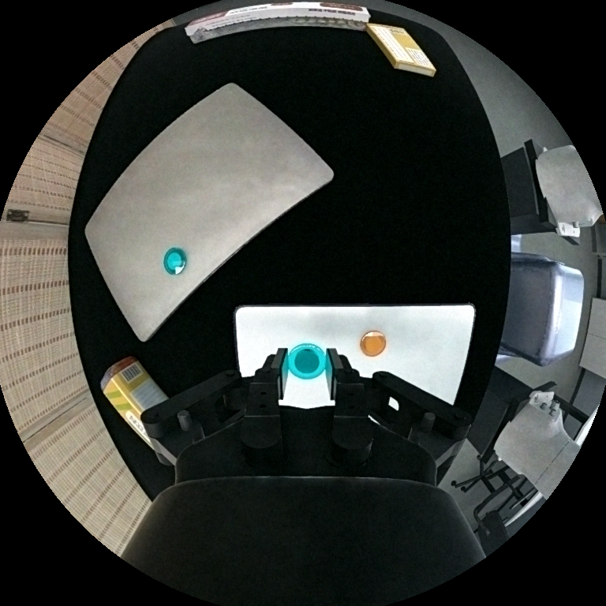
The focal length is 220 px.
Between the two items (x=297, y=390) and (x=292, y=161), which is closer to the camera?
(x=292, y=161)

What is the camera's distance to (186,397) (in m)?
0.079

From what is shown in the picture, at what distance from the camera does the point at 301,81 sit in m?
0.177

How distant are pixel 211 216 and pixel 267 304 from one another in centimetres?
11.0

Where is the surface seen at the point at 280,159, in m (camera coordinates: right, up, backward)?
(-0.023, 0.148, -0.188)

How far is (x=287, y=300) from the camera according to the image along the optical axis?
22.3 cm

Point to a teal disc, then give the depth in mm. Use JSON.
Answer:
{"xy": [306, 355], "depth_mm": 151}

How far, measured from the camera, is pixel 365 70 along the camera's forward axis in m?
0.169

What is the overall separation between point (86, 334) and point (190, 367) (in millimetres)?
237

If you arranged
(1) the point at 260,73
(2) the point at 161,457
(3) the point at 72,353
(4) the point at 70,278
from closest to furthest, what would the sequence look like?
(2) the point at 161,457
(1) the point at 260,73
(4) the point at 70,278
(3) the point at 72,353

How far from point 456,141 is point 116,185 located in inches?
18.53

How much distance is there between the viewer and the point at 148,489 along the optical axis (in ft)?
1.001

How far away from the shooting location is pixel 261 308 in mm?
221

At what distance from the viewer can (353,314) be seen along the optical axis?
0.221m

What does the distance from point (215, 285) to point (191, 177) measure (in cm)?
12.7

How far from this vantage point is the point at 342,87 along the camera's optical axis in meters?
0.177

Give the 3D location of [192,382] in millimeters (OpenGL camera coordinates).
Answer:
(-144, -103, -242)

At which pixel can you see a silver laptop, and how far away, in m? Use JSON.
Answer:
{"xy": [234, 181], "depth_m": 0.192}

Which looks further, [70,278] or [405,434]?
[70,278]
